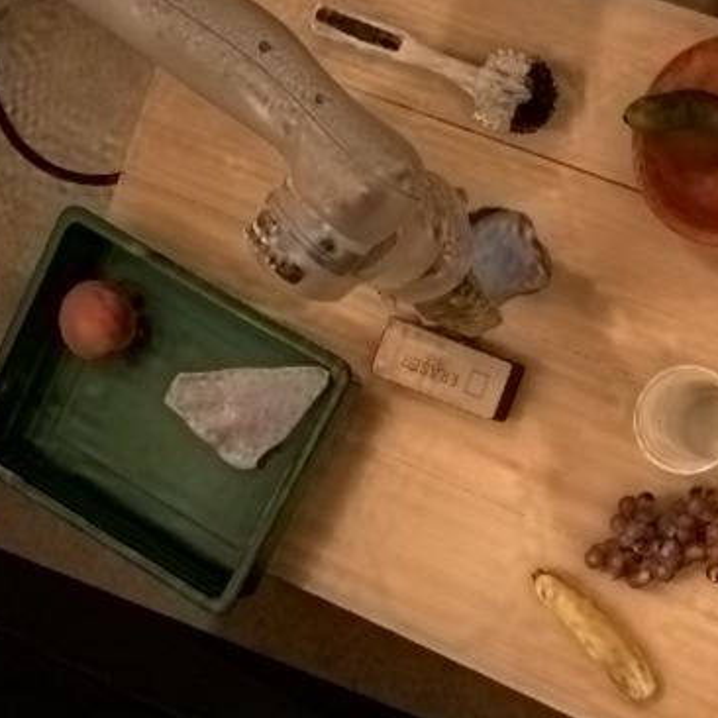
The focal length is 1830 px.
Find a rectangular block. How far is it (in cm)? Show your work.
Position in the image: (471, 383)
Edges: (378, 342), (515, 395)
Span in pixels = √((515 − 378)² + (395 − 342)²) = 147 px
Actual span ≈ 13.2 cm
Depth = focal length × actual span / span in pixels = 1830 × 13.2 / 147 = 164.3 cm
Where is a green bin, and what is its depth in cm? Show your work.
Position in the image: (203, 530)
Edges: (7, 329), (301, 501)
Span in pixels = √((301 − 7)² + (501 − 329)²) = 341 px
Actual span ≈ 33.2 cm
Depth = focal length × actual span / span in pixels = 1830 × 33.2 / 341 = 178.2 cm
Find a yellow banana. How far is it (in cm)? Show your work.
Position in the image: (597, 632)
Edges: (540, 567), (651, 695)
Span in pixels = √((651 − 540)² + (695 − 567)²) = 169 px
Actual span ≈ 14.9 cm
Depth = focal length × actual span / span in pixels = 1830 × 14.9 / 169 = 161.3 cm
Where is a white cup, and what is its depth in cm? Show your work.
Position in the image: (689, 432)
Edges: (661, 370), (714, 466)
Span in pixels = √((714 − 661)² + (466 − 370)²) = 110 px
Actual span ≈ 8.8 cm
Depth = focal length × actual span / span in pixels = 1830 × 8.8 / 110 = 146.4 cm
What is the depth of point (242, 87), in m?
1.207
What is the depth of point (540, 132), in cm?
161.4
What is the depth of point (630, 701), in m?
1.593
